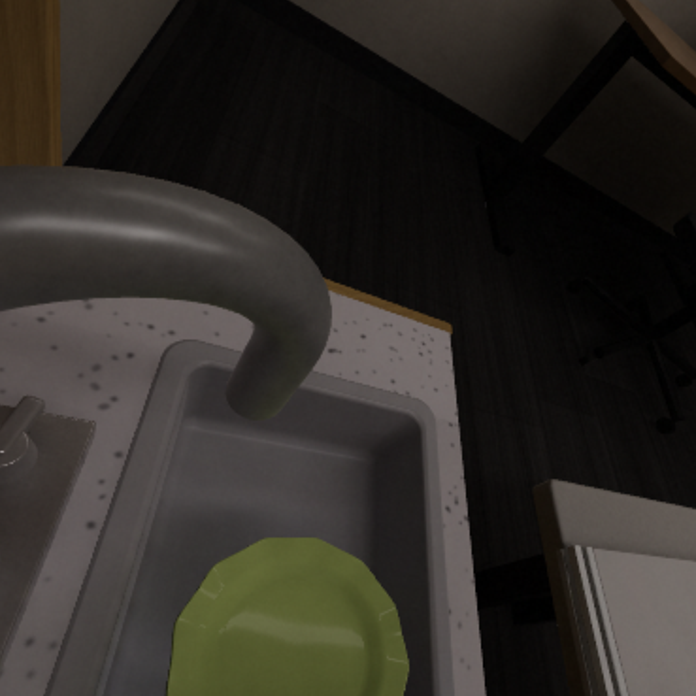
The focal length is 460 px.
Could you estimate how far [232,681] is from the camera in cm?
18.0

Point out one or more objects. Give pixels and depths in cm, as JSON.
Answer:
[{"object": "plate", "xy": [325, 632], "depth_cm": 20.3}]

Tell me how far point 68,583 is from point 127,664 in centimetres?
7.8

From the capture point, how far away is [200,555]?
29.7 cm

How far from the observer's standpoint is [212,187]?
116.5 centimetres

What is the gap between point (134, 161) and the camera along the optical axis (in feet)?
3.64

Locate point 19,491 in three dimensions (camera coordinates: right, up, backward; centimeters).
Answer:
(-12.7, -5.7, -20.9)

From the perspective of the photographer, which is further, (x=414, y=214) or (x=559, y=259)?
(x=559, y=259)

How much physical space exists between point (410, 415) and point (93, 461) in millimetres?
189

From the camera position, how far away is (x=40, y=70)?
0.808 ft

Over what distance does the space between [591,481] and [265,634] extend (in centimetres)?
124.8

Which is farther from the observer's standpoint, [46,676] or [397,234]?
[397,234]

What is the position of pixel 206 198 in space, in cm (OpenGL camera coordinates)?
(-1.9, 2.2, -7.1)

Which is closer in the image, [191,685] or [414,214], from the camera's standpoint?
[191,685]

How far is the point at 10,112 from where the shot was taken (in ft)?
0.87

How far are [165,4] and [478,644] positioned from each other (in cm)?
151.5

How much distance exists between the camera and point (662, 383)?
1442 millimetres

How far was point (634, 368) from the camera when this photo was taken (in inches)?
62.61
